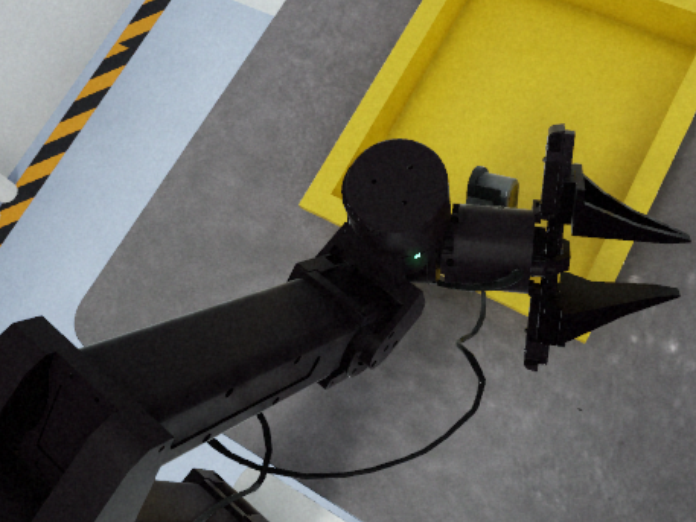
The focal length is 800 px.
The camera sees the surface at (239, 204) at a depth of 81.9cm.
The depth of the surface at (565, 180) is 50.2cm.
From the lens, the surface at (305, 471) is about 72.2cm away.
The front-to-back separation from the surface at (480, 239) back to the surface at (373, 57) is 33.2cm.
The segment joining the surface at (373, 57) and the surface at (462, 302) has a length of 28.7cm.
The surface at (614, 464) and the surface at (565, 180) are 30.0cm apart.
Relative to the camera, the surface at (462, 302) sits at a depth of 74.8cm.
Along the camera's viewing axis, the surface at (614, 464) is 68.0cm out.
